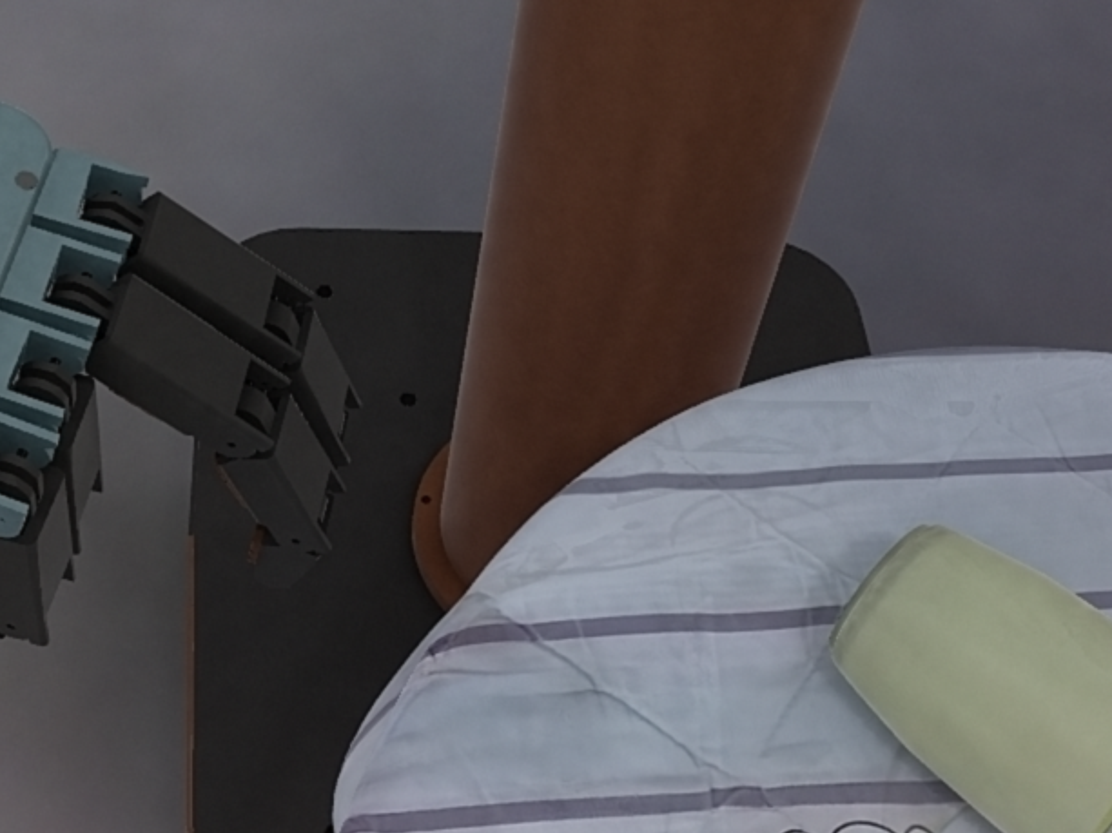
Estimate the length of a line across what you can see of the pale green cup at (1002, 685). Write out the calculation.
Real span: about 7.6 cm
Endpoints: (931, 770), (1077, 596)
Span in the image = sqrt((1077 - 931)^2 + (770 - 596)^2) = 227 px
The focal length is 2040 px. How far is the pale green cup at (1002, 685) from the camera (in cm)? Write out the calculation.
Distance = focal length * real span / span in the image = 2040 * 7.6 / 227 = 68.3 cm
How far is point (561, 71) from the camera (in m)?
0.925
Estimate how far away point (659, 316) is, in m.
1.016
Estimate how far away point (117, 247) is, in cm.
48.6
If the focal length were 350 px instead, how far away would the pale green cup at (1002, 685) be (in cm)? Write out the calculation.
Distance = focal length * real span / span in the image = 350 * 7.6 / 227 = 11.7 cm
